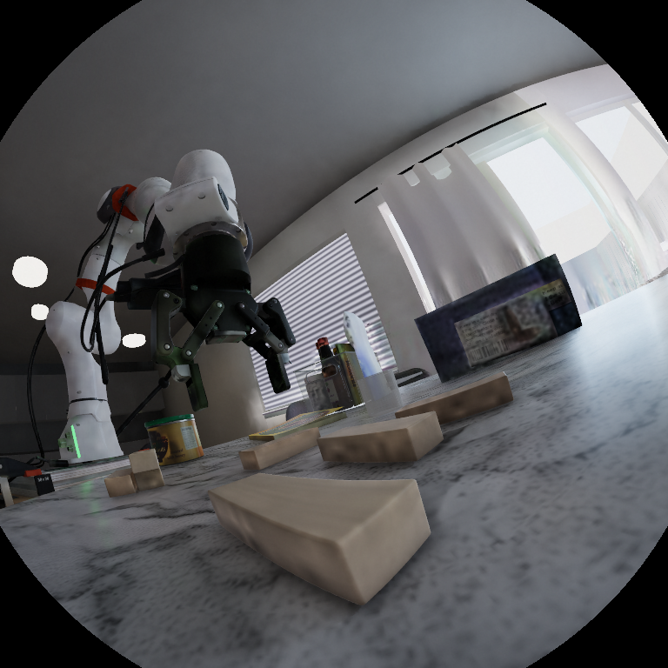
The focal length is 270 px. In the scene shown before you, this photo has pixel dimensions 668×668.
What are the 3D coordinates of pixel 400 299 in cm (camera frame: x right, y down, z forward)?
(46.2, -23.9, 179.5)

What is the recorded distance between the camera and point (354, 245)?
2009 millimetres

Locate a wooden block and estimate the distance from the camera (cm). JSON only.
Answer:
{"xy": [341, 544], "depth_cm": 3.1}

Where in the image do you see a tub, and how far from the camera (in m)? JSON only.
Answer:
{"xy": [173, 440], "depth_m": 0.315}

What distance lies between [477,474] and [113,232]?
2.116 feet

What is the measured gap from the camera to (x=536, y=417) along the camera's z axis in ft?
0.28

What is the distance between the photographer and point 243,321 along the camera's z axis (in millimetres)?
248

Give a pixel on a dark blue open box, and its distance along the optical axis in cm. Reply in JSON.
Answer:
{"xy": [525, 325], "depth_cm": 33.1}

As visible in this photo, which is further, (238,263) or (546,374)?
(238,263)

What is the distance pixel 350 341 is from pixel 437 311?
0.848 feet

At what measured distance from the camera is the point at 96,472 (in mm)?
320

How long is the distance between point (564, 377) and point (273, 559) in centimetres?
16.6

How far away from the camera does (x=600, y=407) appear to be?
5.6 cm

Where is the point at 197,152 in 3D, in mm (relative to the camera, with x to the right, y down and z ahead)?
(-181, -240, 261)

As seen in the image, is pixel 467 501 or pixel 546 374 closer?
pixel 467 501

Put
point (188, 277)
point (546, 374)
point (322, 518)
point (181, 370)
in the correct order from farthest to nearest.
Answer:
1. point (188, 277)
2. point (181, 370)
3. point (546, 374)
4. point (322, 518)

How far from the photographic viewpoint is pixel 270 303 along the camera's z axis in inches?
11.11

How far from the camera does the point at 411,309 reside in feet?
5.73

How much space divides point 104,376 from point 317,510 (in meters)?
0.42

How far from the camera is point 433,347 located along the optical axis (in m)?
0.43
